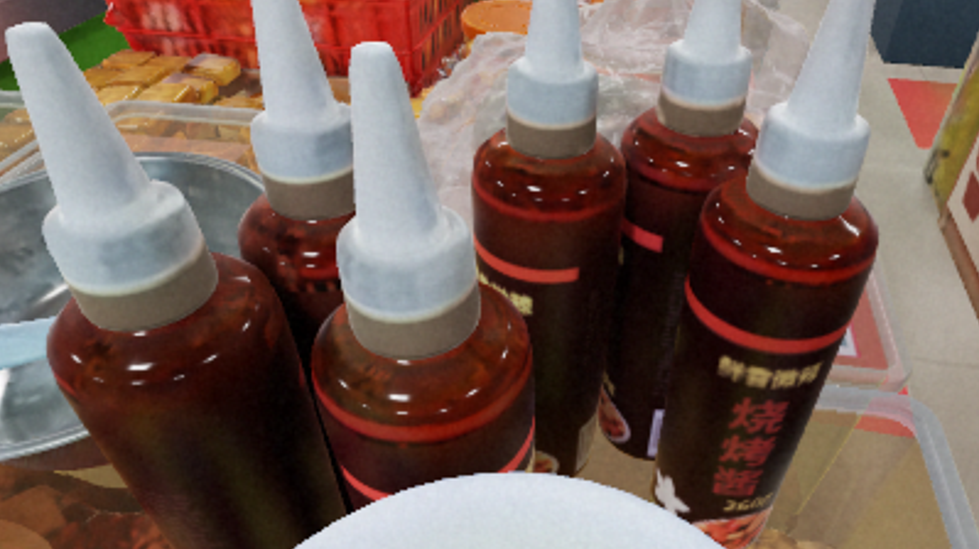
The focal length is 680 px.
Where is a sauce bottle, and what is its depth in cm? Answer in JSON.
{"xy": [742, 270], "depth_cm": 18.1}
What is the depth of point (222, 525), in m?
0.177
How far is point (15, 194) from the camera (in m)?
0.349
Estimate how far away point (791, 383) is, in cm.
20.2
